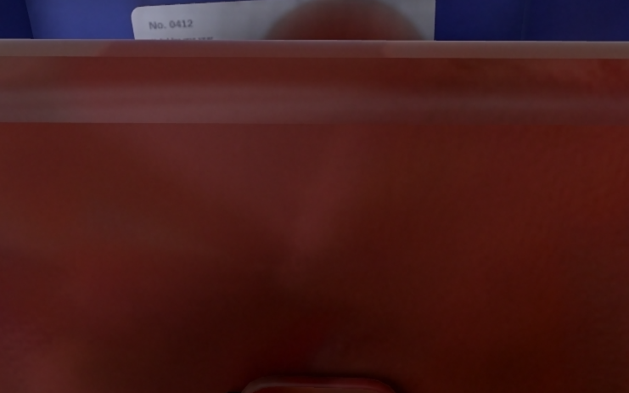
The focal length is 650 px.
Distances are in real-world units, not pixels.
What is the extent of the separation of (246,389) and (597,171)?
0.06 meters

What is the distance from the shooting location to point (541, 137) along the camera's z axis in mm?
83

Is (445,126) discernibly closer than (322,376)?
Yes

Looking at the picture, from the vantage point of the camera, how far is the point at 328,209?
0.09 metres

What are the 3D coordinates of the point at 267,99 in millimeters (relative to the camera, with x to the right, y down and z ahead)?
(-6, -12, 82)

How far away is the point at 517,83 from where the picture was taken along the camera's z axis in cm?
8.2

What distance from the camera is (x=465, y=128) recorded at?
0.271ft

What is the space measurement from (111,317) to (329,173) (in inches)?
1.60

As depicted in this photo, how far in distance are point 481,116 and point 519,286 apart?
1.09 inches

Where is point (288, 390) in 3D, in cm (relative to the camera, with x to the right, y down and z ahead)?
(-0.4, 2.9, 9.9)

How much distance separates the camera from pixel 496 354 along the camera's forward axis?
10.1 centimetres

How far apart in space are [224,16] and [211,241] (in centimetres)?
10.8

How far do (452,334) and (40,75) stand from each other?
0.07m

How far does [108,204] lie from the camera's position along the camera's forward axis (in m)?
0.09

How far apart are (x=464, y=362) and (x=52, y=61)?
0.243ft

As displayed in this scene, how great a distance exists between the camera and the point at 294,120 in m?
0.08

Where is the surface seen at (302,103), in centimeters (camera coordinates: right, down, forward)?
(-0.1, -1.2, 8.2)

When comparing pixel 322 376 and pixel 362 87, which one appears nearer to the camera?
pixel 362 87

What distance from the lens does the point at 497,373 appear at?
0.337ft

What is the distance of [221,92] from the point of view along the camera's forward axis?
8.2cm
